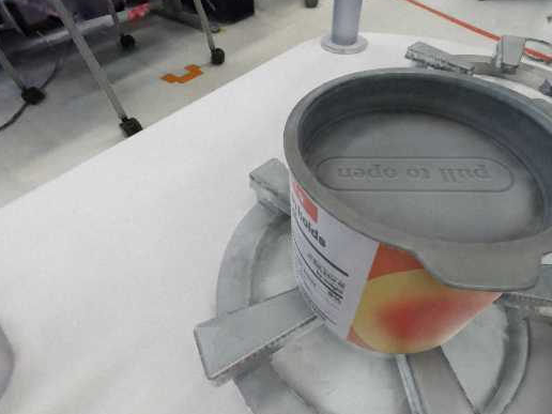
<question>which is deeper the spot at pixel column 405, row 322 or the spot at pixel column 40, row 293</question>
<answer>spot at pixel column 40, row 293</answer>
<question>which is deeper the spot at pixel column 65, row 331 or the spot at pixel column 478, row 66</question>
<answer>spot at pixel column 478, row 66</answer>
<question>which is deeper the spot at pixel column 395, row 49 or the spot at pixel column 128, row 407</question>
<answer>spot at pixel column 395, row 49</answer>
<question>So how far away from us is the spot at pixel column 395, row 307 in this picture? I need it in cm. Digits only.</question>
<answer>6.6</answer>
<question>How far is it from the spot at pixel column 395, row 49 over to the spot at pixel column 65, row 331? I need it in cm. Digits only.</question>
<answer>31.3</answer>
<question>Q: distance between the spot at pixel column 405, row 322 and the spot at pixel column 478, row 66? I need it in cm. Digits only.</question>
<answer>25.1</answer>
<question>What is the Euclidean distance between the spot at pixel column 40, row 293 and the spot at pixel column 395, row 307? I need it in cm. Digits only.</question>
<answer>14.6</answer>
